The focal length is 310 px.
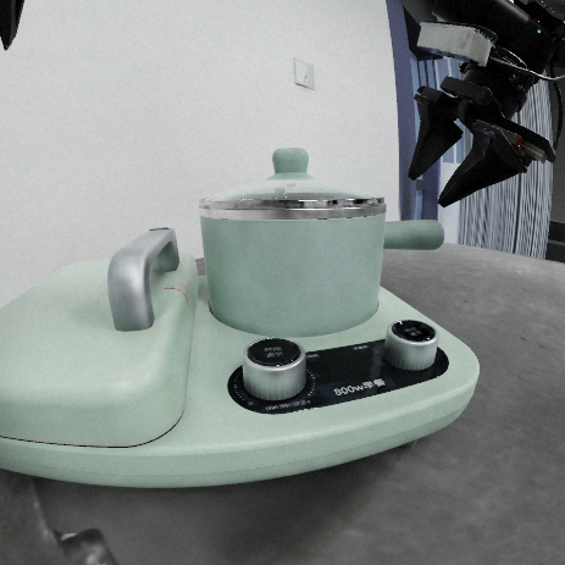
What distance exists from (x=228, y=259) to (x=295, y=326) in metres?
0.065

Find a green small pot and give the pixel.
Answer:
[253, 286]

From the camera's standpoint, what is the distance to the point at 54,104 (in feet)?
1.193

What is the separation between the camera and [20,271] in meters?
0.393

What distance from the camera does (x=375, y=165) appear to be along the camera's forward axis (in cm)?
121.3

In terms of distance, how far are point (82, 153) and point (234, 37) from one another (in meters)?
0.480

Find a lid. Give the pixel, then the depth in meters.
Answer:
[287,192], 0.194 meters

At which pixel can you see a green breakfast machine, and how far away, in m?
(60, 382), 0.100 m

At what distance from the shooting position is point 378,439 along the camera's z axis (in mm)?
133

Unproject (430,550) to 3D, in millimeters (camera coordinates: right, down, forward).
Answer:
(74, 134, 98)

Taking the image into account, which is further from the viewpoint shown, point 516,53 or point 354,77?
point 354,77

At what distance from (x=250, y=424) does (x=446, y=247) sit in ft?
2.547

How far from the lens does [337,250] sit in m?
0.193

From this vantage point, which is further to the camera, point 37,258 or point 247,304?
point 37,258

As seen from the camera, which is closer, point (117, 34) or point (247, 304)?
point (247, 304)

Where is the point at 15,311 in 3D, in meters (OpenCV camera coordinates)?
(-0.193, 0.023, 0.161)

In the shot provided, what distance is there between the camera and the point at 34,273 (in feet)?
1.361

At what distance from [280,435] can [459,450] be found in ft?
0.432

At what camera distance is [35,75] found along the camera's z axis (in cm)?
31.7

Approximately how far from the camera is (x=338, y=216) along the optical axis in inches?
7.29
